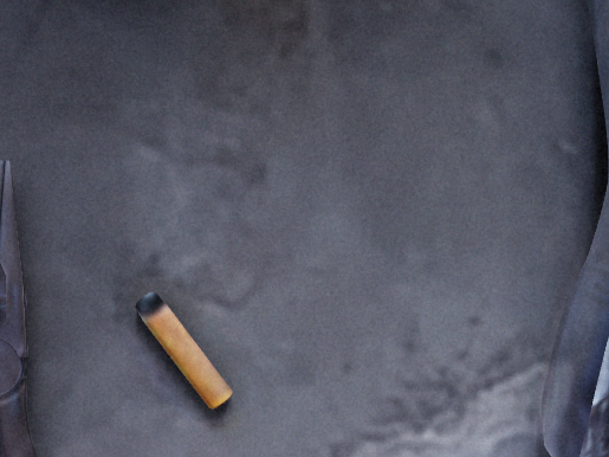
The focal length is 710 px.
> Which is closest to the camera between the spot at pixel (121, 413) and the spot at pixel (374, 7)?
the spot at pixel (121, 413)
> Who is nearer to the camera, the orange cigarette butt at (214, 381) or the spot at pixel (501, 47)?
the orange cigarette butt at (214, 381)
> Range to the spot at pixel (72, 341) (cm)?
18.9 centimetres
> Let me know the depth of the spot at pixel (173, 23). In cm, please.
20.5 centimetres
> I'm wondering how far the spot at pixel (471, 304) is from the orange cigarette butt at (214, 381). In cm, please.
8.3 centimetres
> What's the range from the camera to the spot at pixel (529, 98) (cm)?
23.1 centimetres
> Can you measure the spot at pixel (121, 413) to the spot at pixel (72, 341) (cm)?
2.5 centimetres
> I want to know how far the spot at pixel (471, 304) is from the camera. In cm, please.
21.8 centimetres
